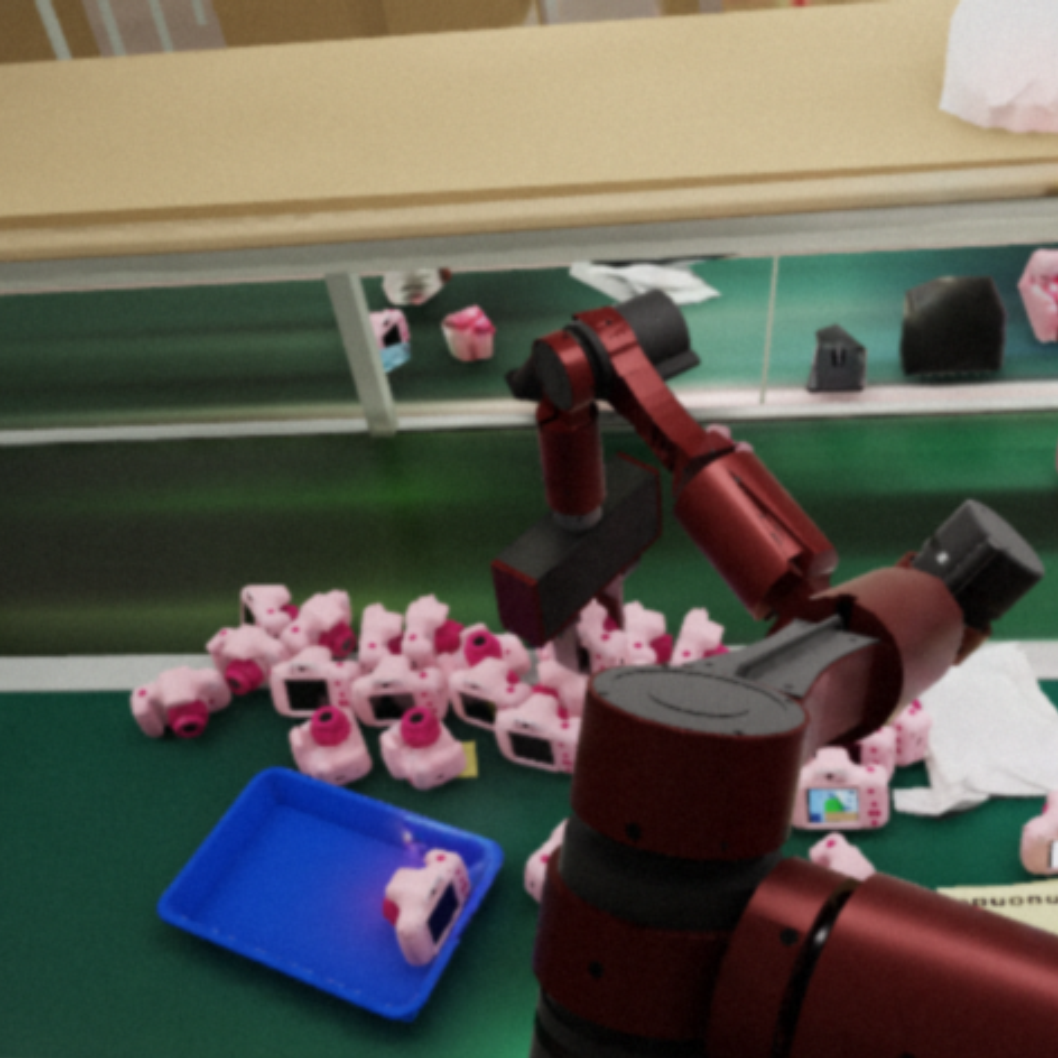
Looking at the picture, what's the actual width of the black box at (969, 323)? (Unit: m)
around 0.12 m

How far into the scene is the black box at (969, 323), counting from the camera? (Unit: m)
around 1.64 m

